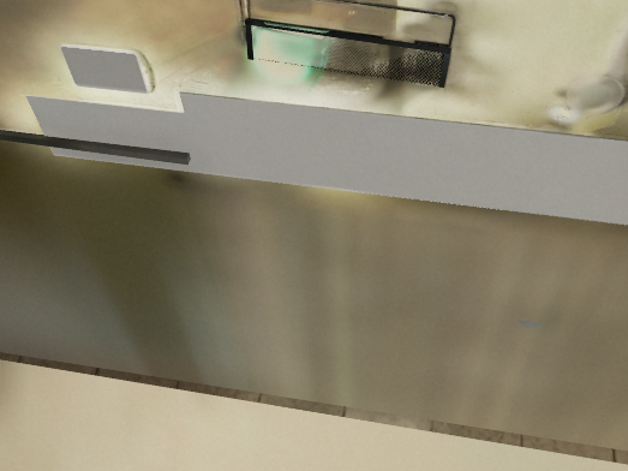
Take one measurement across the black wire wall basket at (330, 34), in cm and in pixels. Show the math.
Physical size ≈ 25.9 cm
Edges: (244, 21), (451, 51)
Size in the image = √((451 − 244)² + (51 − 21)²) = 209 px
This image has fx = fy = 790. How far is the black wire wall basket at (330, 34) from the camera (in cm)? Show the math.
Distance = focal length × physical size / size in the image = 790 × 25.9 / 209 = 97.9 cm
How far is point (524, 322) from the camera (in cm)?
145.4
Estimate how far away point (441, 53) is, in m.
0.972
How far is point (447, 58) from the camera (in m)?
0.971
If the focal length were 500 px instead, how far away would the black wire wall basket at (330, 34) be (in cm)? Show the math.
Distance = focal length × physical size / size in the image = 500 × 25.9 / 209 = 62.0 cm
